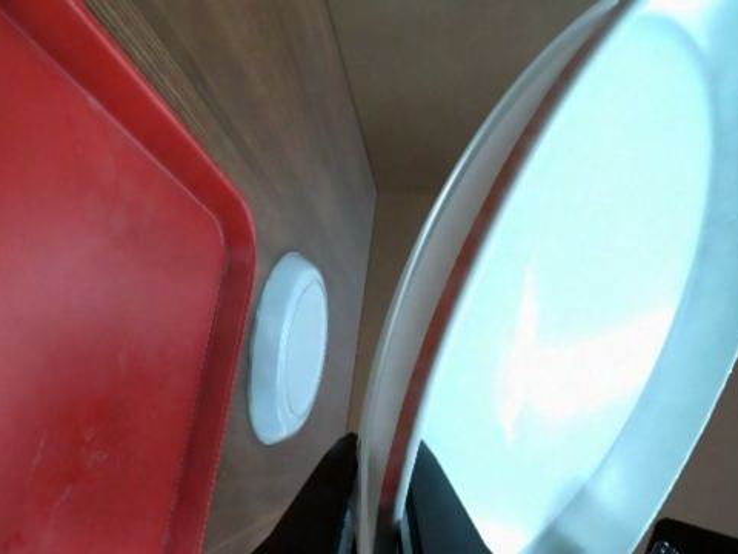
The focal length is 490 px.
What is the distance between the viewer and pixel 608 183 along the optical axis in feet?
0.378

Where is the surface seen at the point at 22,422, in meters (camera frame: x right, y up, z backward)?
(-0.128, -0.054, -0.181)

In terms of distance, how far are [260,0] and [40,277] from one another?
27.0 cm

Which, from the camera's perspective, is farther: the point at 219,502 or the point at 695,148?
the point at 219,502

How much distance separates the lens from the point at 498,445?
12.1cm

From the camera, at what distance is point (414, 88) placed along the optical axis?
2.082ft

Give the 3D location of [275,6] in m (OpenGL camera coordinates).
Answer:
(-0.073, 0.212, -0.387)

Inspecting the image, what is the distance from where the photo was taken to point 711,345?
188mm

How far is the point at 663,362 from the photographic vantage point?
0.192 metres

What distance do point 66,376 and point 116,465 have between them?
6.2 centimetres

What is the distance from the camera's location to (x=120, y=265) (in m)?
0.227

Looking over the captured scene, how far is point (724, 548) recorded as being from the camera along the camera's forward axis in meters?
0.214

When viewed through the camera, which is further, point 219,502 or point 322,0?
point 322,0

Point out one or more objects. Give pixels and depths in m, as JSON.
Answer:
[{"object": "plate", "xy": [289, 334], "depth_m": 0.416}]

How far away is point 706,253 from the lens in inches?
7.09

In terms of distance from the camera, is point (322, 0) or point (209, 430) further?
point (322, 0)

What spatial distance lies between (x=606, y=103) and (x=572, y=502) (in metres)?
0.141

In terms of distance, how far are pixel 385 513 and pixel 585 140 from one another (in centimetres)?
8.3
